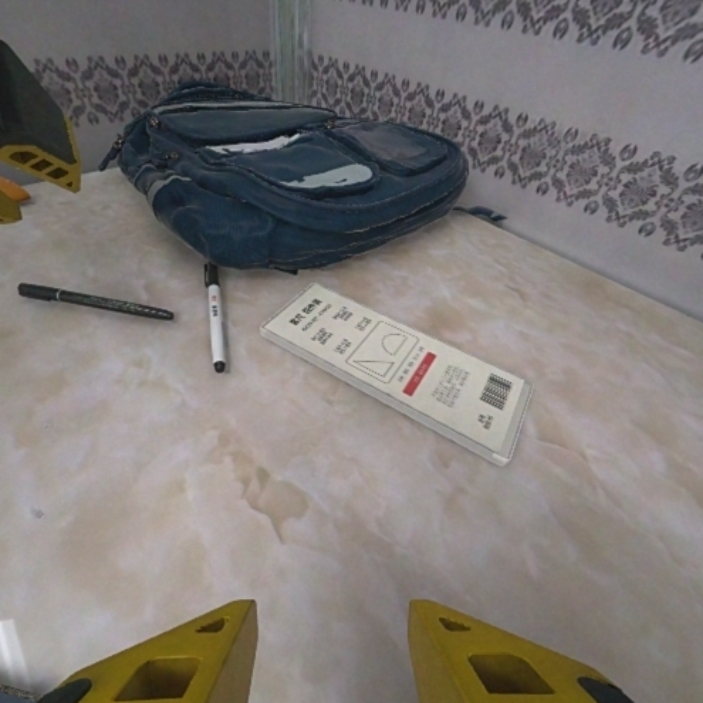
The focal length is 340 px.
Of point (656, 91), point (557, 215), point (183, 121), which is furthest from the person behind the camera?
point (557, 215)

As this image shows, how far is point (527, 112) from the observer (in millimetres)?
429

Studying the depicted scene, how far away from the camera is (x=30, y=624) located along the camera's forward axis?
0.136 meters

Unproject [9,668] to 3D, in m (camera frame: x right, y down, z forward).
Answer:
(-0.146, 0.136, 0.125)

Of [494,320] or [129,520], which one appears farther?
[494,320]

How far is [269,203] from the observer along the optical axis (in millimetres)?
291

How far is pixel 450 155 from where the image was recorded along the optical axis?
42.6cm

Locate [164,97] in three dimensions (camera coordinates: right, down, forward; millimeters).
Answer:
(-288, -380, 520)

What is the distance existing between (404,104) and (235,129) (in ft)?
0.837

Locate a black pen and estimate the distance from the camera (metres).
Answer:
(154, 313), 0.269 metres

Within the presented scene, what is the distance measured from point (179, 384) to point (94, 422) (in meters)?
0.056

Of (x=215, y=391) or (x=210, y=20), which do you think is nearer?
(x=215, y=391)

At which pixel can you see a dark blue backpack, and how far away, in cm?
(237, 175), 30.3 cm

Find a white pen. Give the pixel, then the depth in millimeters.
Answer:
[220,362], 242 millimeters

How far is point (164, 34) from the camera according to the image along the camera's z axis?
19.05 inches

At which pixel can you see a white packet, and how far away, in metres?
(463, 391), 0.251 metres

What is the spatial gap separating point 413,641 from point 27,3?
26.30 inches

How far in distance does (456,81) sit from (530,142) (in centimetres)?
12.6

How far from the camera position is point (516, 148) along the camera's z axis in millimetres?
451

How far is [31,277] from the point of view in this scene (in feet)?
0.962

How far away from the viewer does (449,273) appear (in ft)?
1.224
